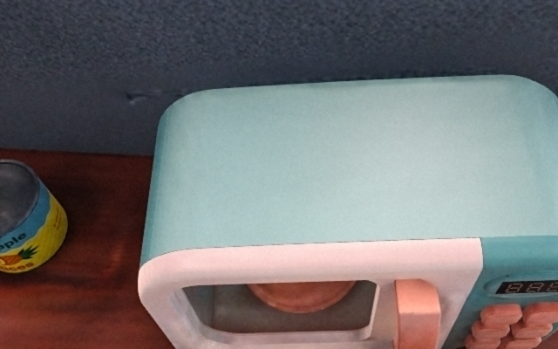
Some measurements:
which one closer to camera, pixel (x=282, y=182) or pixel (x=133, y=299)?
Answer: pixel (x=282, y=182)
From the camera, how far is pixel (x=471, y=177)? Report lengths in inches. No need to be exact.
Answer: ~10in
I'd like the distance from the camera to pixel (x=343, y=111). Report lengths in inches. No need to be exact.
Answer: ~11in
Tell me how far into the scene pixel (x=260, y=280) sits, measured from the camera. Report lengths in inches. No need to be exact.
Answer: ~10in
